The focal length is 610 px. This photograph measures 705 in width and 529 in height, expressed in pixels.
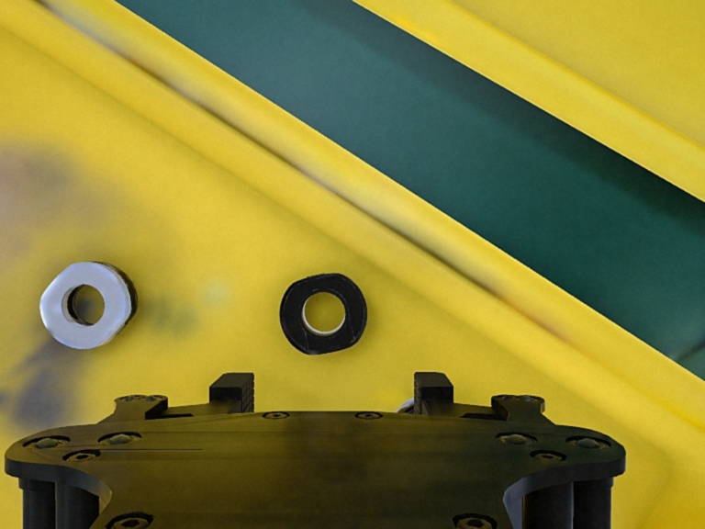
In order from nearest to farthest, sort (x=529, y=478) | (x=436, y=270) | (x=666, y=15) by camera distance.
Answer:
(x=529, y=478)
(x=436, y=270)
(x=666, y=15)

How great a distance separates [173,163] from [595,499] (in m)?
0.160

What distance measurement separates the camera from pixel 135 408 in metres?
0.124

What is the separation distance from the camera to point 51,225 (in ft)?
0.650

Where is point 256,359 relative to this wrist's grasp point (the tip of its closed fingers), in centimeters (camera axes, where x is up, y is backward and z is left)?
(0.6, -4.2, 2.7)

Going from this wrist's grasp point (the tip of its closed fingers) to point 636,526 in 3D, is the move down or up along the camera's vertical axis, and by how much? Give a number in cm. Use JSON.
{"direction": "down", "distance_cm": 4.9}

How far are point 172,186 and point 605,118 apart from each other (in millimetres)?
134

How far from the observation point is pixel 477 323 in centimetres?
19.3

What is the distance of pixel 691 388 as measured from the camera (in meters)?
0.172

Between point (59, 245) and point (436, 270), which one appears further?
point (59, 245)

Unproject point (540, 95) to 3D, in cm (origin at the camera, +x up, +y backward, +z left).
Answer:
(4.7, -17.0, -5.3)

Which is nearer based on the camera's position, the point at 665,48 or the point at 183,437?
the point at 183,437

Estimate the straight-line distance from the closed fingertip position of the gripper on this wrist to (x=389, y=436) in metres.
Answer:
0.066

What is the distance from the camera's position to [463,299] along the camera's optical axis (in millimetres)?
184

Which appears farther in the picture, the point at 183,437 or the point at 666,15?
the point at 666,15

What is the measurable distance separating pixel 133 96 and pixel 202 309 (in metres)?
0.070

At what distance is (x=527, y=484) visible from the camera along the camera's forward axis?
0.251ft

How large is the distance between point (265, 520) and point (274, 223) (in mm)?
142

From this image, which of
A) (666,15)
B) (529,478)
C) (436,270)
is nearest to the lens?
(529,478)

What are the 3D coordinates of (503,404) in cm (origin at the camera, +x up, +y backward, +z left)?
(-2.9, -12.7, -3.2)

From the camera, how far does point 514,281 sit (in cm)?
17.1

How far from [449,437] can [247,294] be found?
0.389 feet

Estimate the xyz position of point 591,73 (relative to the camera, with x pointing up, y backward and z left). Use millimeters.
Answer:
(62, -198, -78)

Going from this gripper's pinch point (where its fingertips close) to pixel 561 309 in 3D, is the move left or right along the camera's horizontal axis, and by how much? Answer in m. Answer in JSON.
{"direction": "right", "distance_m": 0.064}

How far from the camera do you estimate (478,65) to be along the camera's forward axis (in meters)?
0.170

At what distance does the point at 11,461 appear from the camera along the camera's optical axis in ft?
0.270

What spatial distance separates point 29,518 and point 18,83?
0.521ft
